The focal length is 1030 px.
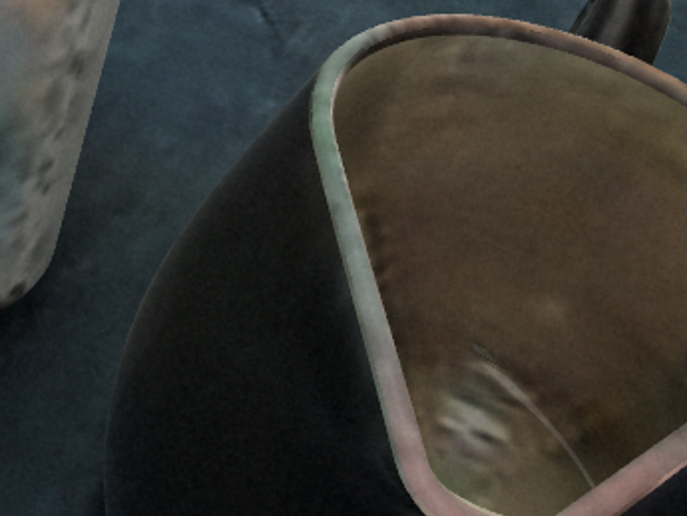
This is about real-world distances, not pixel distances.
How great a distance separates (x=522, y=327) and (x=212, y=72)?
3.94 inches

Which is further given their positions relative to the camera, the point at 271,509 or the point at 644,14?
the point at 644,14

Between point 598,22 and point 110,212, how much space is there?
95mm

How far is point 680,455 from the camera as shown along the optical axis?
0.082 meters

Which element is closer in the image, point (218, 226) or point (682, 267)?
point (218, 226)

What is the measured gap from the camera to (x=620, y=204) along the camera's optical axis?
153mm

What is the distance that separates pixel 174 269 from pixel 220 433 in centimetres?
2.4

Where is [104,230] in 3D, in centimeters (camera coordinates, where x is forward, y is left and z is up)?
(18.9, 4.4, 0.5)

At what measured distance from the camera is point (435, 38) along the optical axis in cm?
12.8

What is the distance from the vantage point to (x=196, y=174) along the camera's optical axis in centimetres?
20.7

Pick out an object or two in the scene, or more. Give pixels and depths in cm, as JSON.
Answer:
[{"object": "black pitcher", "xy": [548, 234], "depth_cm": 16.6}]

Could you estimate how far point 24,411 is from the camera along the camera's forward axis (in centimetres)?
15.6

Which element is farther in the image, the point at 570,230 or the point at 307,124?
the point at 570,230

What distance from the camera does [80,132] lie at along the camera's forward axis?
15.7 cm

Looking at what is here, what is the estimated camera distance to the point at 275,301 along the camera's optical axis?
0.316ft

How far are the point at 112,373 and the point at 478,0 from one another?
180mm

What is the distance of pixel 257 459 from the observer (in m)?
0.101

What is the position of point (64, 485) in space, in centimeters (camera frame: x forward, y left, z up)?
(14.9, 4.0, -3.2)
